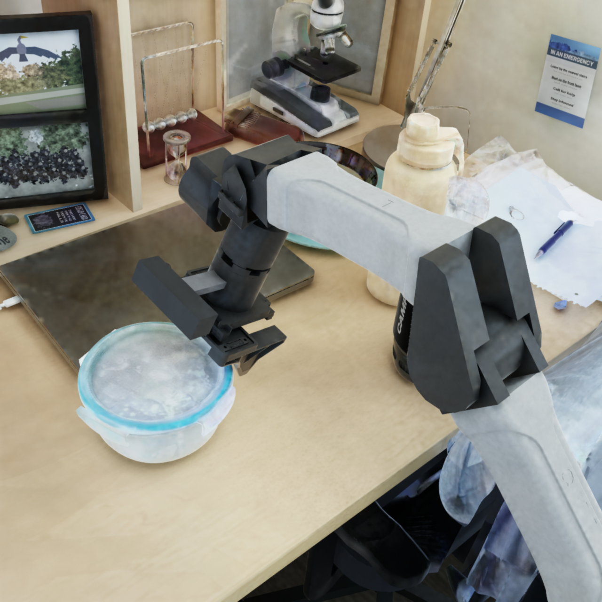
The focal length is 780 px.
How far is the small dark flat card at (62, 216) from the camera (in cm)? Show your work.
Real size ≈ 9.1 cm
Edges: (28, 224), (90, 210)
Size in pixels = √((90 − 28)² + (224 − 210)²) = 64 px
Depth = focal length × real size ÷ size in pixels = 780 × 9.1 ÷ 64 = 110.9 cm
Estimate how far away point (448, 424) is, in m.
0.918
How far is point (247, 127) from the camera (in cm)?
137.3
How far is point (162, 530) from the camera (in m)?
0.780
